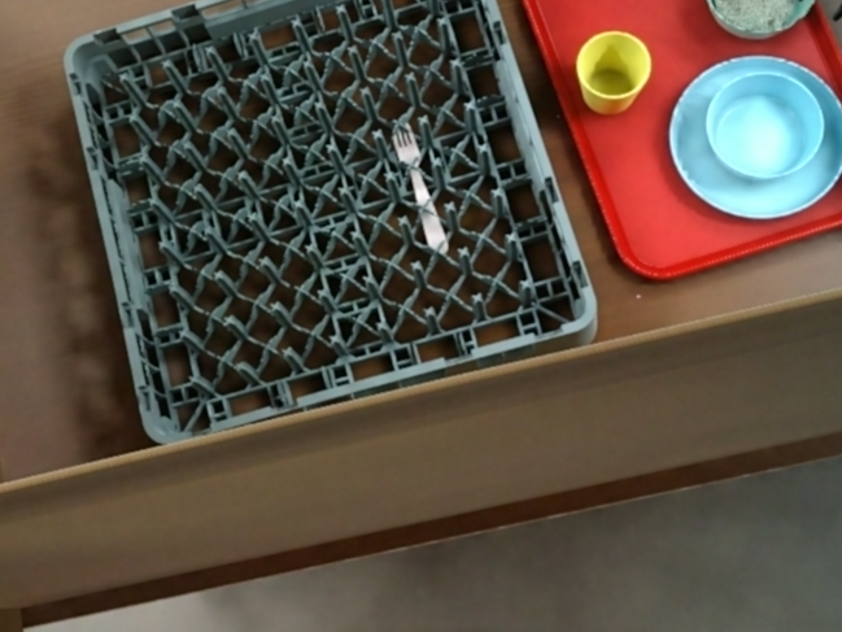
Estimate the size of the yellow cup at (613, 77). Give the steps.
True span: about 9.4 cm
Opposite edges: (613, 32), (613, 114)
Apparent span = 114 - 32 = 82 px
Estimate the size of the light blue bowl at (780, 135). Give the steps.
True span: about 11.7 cm
Opposite edges: (711, 143), (819, 106)
Apparent span = sqrt((819 - 711)^2 + (143 - 106)^2) = 114 px
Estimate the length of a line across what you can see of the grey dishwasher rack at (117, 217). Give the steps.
True span: about 50.1 cm
Opposite edges: (102, 230), (537, 128)
Apparent span = sqrt((537 - 102)^2 + (230 - 128)^2) = 447 px
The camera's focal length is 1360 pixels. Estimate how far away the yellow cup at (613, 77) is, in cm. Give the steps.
Depth = focal length * true span / apparent span = 1360 * 9.4 / 82 = 155.9 cm
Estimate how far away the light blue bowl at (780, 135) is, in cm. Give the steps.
Depth = focal length * true span / apparent span = 1360 * 11.7 / 114 = 139.6 cm
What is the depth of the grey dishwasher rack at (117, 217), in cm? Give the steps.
Depth = focal length * true span / apparent span = 1360 * 50.1 / 447 = 152.4 cm
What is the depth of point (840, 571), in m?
2.086
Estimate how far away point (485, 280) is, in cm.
150.5
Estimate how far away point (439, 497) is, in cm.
122.7
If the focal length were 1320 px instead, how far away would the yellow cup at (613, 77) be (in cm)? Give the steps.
Depth = focal length * true span / apparent span = 1320 * 9.4 / 82 = 151.3 cm
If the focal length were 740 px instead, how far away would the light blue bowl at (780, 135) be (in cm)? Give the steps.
Depth = focal length * true span / apparent span = 740 * 11.7 / 114 = 75.9 cm
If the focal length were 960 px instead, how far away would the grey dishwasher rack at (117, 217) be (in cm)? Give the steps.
Depth = focal length * true span / apparent span = 960 * 50.1 / 447 = 107.6 cm
